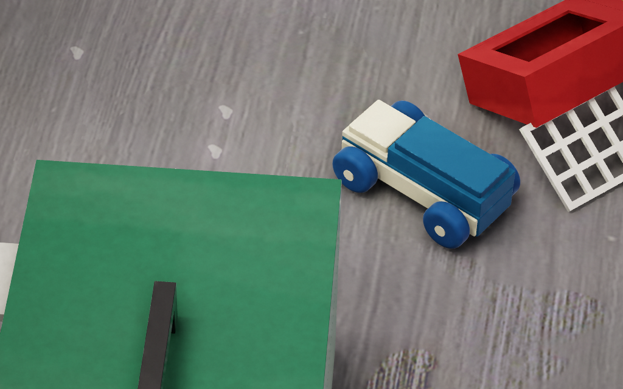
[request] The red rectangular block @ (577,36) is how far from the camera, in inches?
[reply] 54.4
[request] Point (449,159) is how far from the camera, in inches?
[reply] 50.0
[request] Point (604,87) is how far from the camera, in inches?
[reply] 52.1
